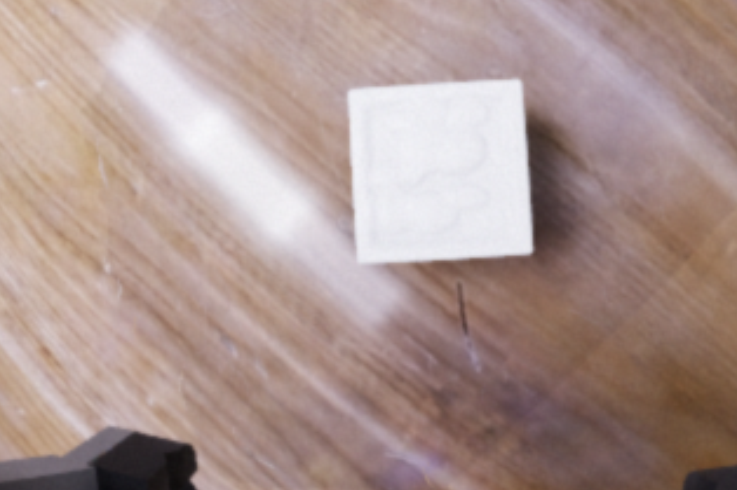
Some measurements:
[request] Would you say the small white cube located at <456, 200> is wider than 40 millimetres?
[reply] Yes.
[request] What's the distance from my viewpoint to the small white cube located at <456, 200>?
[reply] Around 177 millimetres.
